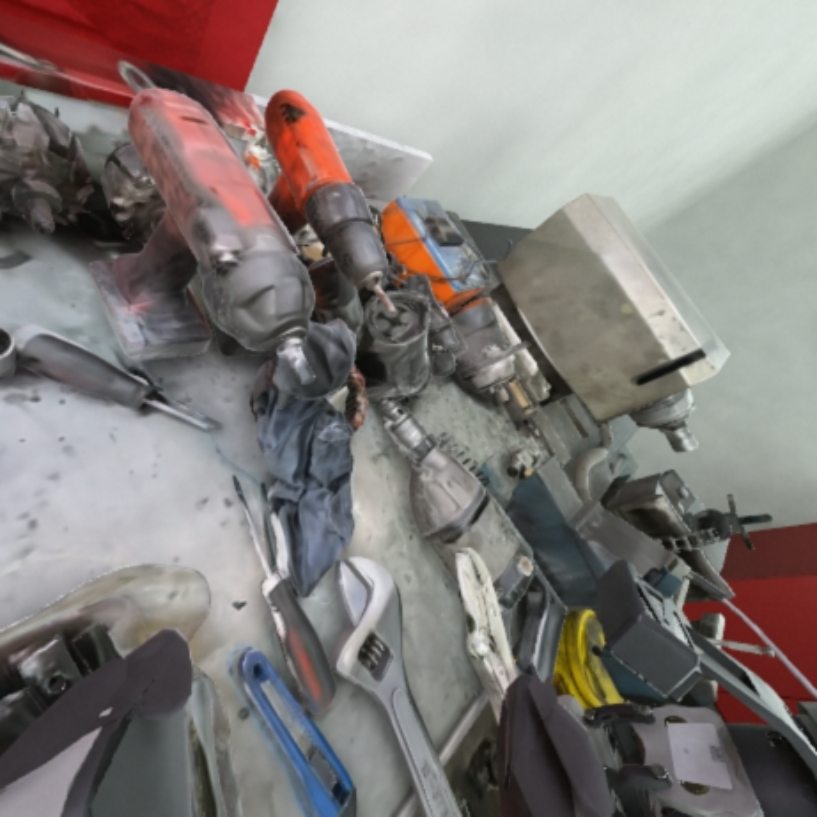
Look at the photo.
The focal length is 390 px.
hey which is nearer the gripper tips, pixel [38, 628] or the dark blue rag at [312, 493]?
pixel [38, 628]
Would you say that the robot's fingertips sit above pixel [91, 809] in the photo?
yes
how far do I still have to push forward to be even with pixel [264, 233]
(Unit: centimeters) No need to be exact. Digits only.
18
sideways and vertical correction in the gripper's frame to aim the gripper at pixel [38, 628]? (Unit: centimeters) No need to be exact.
left 20 / down 12
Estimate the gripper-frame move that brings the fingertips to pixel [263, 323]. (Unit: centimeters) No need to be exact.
left 6 / up 7 / forward 16
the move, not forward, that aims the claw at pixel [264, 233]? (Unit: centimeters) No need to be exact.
left 6 / up 13
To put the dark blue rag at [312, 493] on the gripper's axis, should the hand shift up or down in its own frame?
down
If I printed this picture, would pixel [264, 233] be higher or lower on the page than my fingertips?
higher
